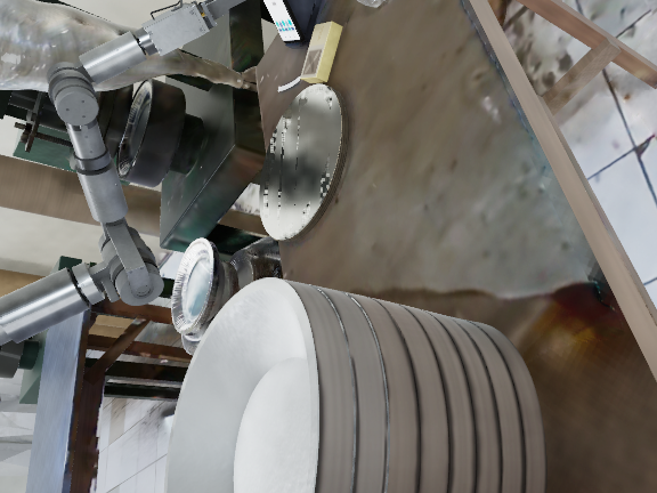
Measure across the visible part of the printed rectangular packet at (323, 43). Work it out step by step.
True size ≈ 9.7 cm
Endpoints: (312, 83), (330, 21)
Size in pixels = √((330 - 312)² + (83 - 21)²) = 65 px
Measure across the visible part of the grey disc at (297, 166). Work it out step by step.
True size ≈ 24.7 cm
Endpoints: (274, 238), (325, 85)
Size in pixels = √((325 - 274)² + (238 - 85)²) = 161 px
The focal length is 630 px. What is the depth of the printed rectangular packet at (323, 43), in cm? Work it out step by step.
Depth = focal length · true size / size in pixels = 630 · 9.7 / 65 = 94.0 cm
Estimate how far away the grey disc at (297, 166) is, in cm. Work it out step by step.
Depth = focal length · true size / size in pixels = 630 · 24.7 / 161 = 96.7 cm
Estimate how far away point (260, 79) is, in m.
1.215
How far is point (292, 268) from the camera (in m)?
0.947
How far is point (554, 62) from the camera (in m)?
1.717
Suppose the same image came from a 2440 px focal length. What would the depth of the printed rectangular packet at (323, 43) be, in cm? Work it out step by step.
Depth = focal length · true size / size in pixels = 2440 · 9.7 / 65 = 364.1 cm
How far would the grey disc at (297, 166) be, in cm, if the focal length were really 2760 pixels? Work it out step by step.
Depth = focal length · true size / size in pixels = 2760 · 24.7 / 161 = 423.4 cm
